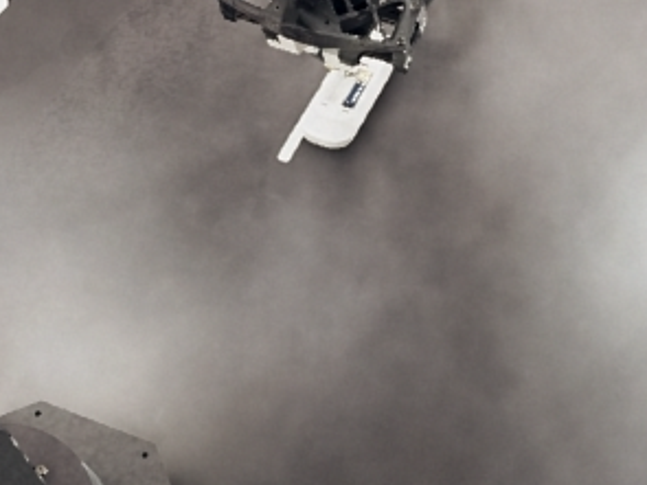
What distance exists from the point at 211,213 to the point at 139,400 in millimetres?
175

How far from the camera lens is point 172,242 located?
0.73 meters

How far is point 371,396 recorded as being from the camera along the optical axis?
2.146 ft

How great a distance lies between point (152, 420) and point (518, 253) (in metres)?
0.31

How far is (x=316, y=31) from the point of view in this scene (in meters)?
0.65

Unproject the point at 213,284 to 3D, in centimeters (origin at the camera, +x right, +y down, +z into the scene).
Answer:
(-8.5, 3.2, 70.7)

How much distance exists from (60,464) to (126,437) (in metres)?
0.09

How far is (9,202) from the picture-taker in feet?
2.46

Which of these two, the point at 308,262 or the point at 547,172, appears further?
the point at 547,172

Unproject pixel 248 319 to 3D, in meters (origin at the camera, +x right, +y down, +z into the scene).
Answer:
(-0.056, 0.058, 0.689)

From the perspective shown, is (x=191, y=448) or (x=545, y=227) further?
(x=545, y=227)

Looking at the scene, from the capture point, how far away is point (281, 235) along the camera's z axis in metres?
0.74

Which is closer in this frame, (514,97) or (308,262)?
(308,262)

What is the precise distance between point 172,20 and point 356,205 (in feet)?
0.94

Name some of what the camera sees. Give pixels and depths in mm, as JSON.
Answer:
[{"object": "white remote controller", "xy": [319, 123], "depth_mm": 794}]

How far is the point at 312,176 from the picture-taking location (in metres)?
0.78

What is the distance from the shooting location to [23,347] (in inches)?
26.26

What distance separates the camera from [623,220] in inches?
29.94
